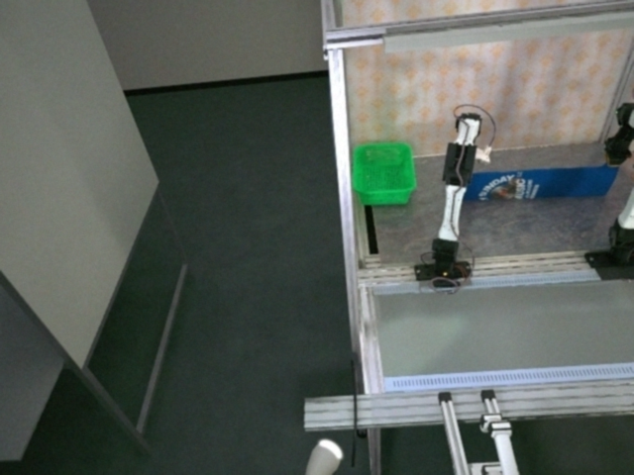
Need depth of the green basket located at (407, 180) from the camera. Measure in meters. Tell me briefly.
Roughly 2.04 m.

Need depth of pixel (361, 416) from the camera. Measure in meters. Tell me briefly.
Roughly 1.32 m.

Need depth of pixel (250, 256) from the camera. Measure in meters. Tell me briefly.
Roughly 2.97 m.

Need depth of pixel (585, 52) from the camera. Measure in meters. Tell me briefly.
Roughly 1.94 m.

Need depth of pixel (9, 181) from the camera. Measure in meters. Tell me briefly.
Roughly 1.30 m.

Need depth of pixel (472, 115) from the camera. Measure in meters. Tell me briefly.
Roughly 1.61 m.

